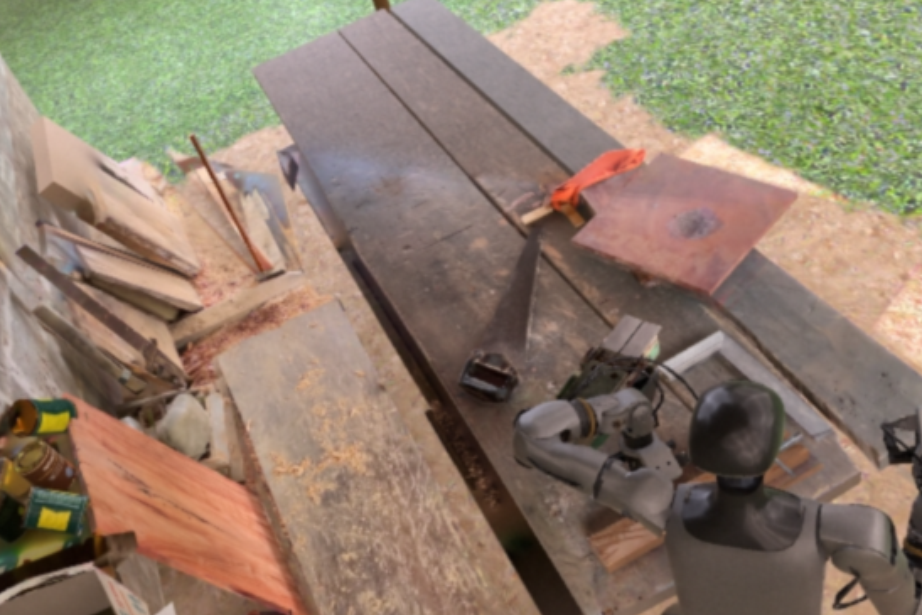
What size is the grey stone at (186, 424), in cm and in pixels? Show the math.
Physical size ≈ 16.3 cm
Edges: (168, 409), (207, 443)
Size in pixels = √((207 - 168)² + (443 - 409)²) = 52 px
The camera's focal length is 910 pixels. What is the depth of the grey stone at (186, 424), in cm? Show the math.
Depth = focal length · physical size / size in pixels = 910 · 16.3 / 52 = 285.2 cm
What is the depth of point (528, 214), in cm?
224.1
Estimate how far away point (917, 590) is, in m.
1.25
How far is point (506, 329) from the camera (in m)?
1.98
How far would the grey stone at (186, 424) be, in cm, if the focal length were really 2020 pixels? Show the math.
Depth = focal length · physical size / size in pixels = 2020 · 16.3 / 52 = 633.2 cm
